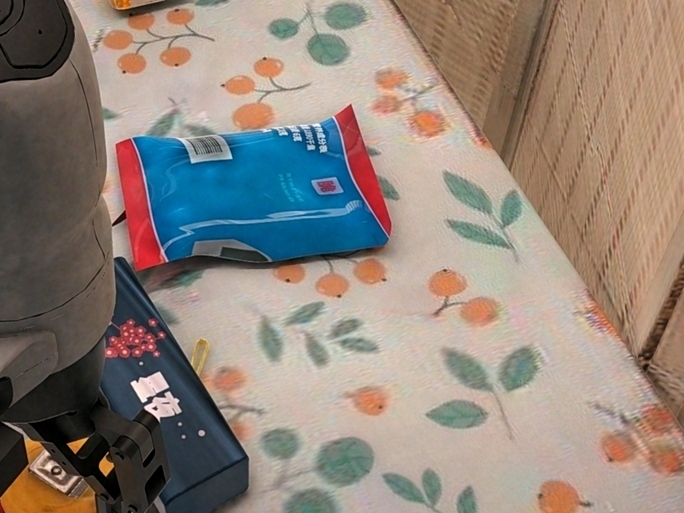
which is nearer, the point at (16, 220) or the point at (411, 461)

The point at (16, 220).

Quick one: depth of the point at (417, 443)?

About 30.2 inches.

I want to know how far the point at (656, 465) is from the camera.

About 30.3 inches.

